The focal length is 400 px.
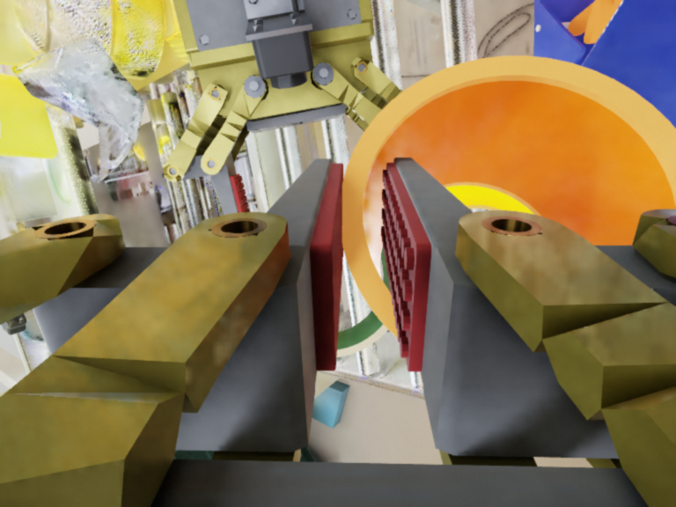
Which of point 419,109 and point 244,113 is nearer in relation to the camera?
point 419,109

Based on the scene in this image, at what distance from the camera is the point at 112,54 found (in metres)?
0.403

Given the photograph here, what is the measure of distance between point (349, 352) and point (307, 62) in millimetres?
135

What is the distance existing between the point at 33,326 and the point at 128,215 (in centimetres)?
55.3

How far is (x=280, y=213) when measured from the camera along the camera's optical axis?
63 millimetres

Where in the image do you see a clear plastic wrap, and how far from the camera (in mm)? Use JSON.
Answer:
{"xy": [59, 74], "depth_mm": 353}

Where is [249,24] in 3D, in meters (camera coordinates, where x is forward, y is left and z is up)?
(0.180, 0.040, 0.104)

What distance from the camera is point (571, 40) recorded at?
235 millimetres

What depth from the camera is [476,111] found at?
0.110 meters

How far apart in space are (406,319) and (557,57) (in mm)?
262

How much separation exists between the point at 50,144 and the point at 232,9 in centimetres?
37.0

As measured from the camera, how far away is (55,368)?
23 millimetres

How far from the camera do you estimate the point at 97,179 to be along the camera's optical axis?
3.569ft

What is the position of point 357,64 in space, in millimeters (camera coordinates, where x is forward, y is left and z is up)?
(199, -10, 95)

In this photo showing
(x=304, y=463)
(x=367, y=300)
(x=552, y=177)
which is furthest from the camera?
(x=552, y=177)

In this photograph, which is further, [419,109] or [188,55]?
[188,55]

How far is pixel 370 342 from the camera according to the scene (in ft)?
0.650

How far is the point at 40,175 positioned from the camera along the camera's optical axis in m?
0.509
